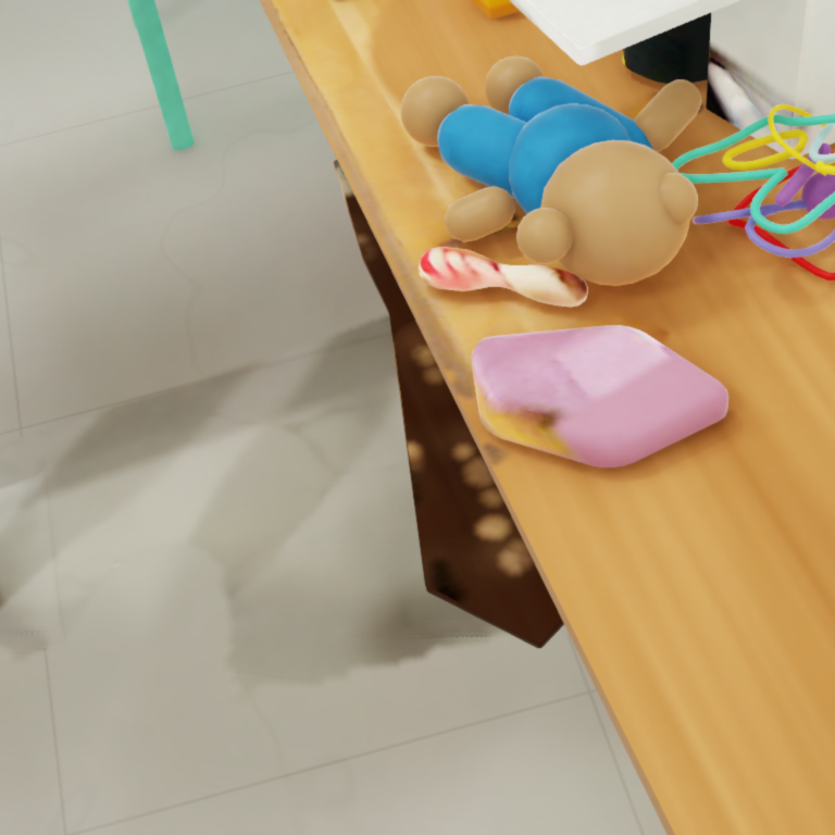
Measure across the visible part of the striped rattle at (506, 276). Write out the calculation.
Physical size: about 12.1 cm
Endpoints: (418, 264), (588, 288)
Apparent size = sqrt((588 - 418)^2 + (288 - 264)^2) = 172 px
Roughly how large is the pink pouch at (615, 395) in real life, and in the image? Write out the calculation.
Physical size: about 15.7 cm
Endpoints: (478, 408), (722, 385)
Apparent size = sqrt((722 - 478)^2 + (408 - 385)^2) = 245 px
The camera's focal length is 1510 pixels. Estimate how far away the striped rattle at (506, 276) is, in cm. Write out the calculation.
Distance = focal length * physical size / apparent size = 1510 * 12.1 / 172 = 106.2 cm
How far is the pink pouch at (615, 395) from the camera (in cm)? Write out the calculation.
Distance = focal length * physical size / apparent size = 1510 * 15.7 / 245 = 96.8 cm
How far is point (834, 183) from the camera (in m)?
1.045
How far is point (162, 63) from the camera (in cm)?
222.8
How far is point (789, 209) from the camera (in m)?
1.055
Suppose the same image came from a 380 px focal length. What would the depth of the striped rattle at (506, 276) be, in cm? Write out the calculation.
Distance = focal length * physical size / apparent size = 380 * 12.1 / 172 = 26.7 cm
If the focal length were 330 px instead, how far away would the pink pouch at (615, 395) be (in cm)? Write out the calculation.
Distance = focal length * physical size / apparent size = 330 * 15.7 / 245 = 21.1 cm
